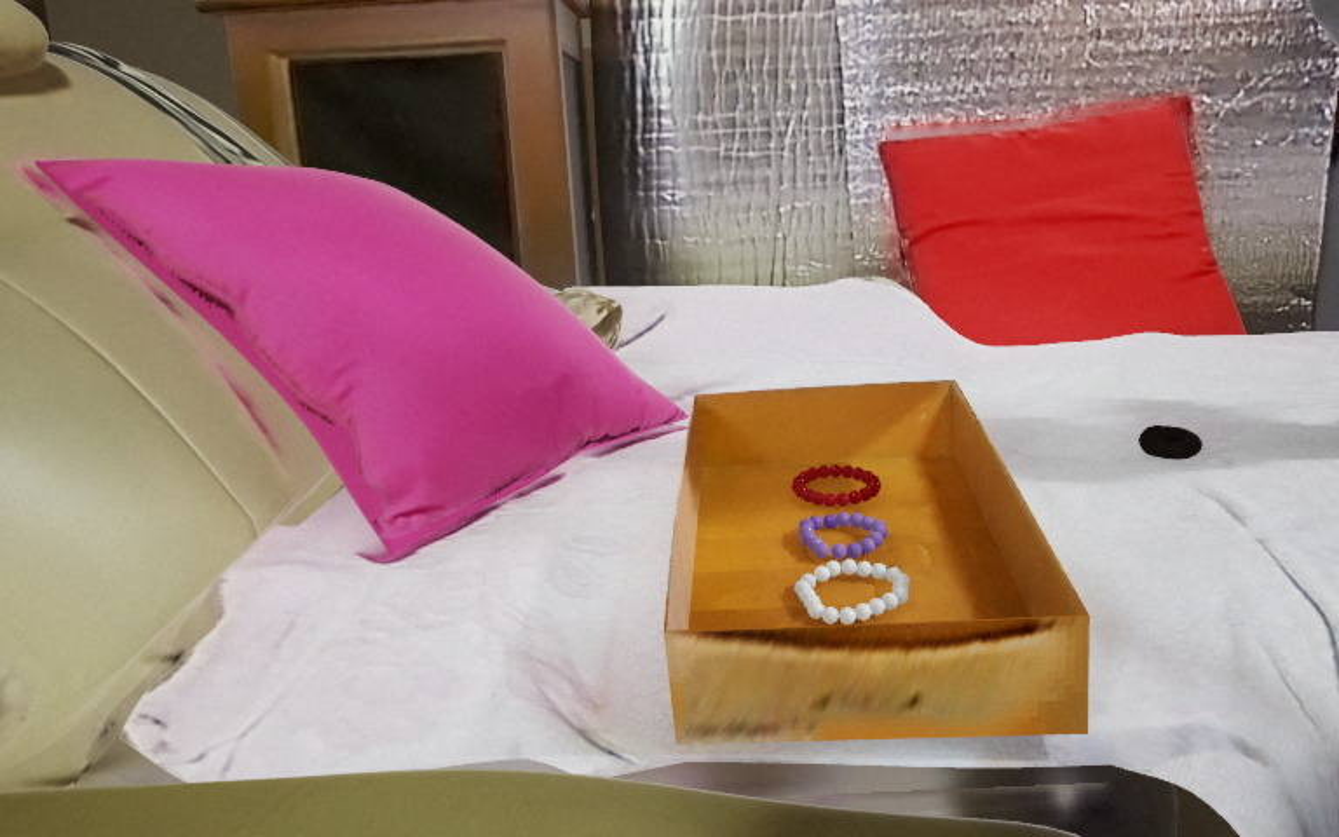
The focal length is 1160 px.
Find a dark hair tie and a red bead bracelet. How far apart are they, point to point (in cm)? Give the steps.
Dark hair tie: pixel (1179, 440), depth ≈ 93.1 cm
Red bead bracelet: pixel (825, 499), depth ≈ 82.0 cm
Offset across the image ≈ 30.1 cm
Depth offset = 93.1 - 82.0 = 11.1 cm
Total distance = √(offset across the image² + depth offset²) = √(30.1² + 11.1²) = 32.1 cm
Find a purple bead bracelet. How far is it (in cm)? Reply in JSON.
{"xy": [808, 536], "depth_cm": 76.0}
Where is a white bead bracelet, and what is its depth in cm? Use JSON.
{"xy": [858, 612], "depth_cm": 66.5}
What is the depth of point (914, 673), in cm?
55.2
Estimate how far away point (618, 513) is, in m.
0.834
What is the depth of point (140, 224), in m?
0.848
